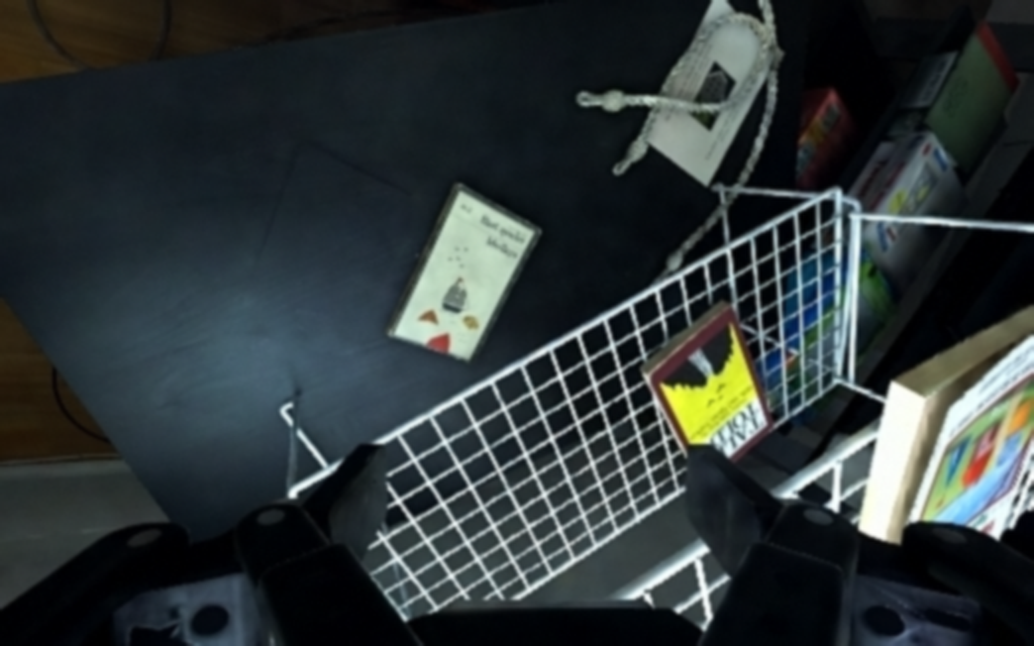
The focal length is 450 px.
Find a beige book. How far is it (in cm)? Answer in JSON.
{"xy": [501, 243], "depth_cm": 49.7}
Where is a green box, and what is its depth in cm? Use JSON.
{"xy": [984, 85], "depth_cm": 90.9}
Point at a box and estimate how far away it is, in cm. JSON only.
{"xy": [936, 79], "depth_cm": 87.6}
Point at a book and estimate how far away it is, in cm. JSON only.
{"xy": [715, 358], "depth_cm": 41.7}
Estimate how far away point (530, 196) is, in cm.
51.0
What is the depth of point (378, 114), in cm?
42.4
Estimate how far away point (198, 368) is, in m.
0.438
